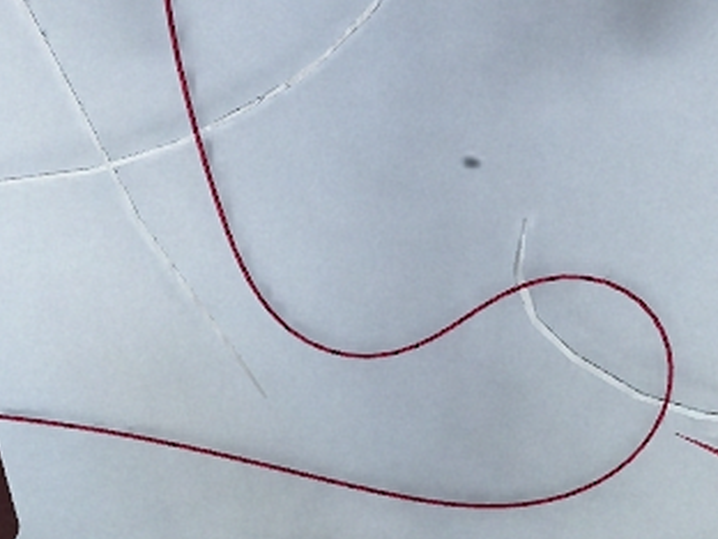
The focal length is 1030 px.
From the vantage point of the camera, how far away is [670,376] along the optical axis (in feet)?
0.684

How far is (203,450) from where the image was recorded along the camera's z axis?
0.228 metres

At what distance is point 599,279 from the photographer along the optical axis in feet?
0.654

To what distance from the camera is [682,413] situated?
0.214m
